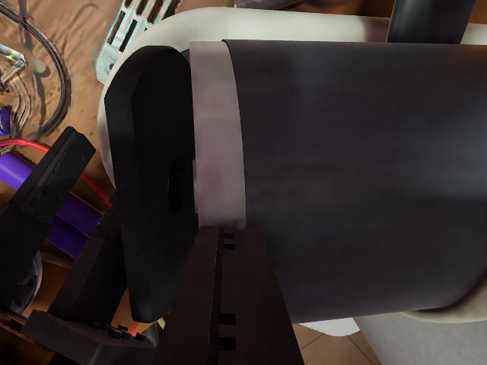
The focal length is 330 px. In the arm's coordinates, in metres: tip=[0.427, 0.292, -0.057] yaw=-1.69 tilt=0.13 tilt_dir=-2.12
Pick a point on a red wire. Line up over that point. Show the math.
Red wire: pixel (32, 144)
Going straight down, the gripper lands at: (224, 237)
Error right in the picture ≈ -0.101 m
Error up in the picture ≈ -0.018 m (measured in the arm's xy plane; from this camera angle, the point appears above the landing spot)
Picture right, in the arm's axes = (cos(yaw), sin(yaw)) = (cos(-1.69), sin(-1.69)) = (-0.119, -0.993)
Picture up, in the arm's axes = (-sin(yaw), cos(yaw)) = (0.993, -0.119)
Move = error right · picture right + error up · picture up = -0.101 · (-0.119, -0.993) + (-0.018) · (0.993, -0.119) = (-0.006, 0.102) m
New position = tip + move = (0.427, 0.292) + (-0.006, 0.102) = (0.421, 0.394) m
Length of the move = √((-0.006)² + 0.102²) = 0.102 m
Lined up before moving (within 0.02 m)? 0.102 ≥ 0.02, so no
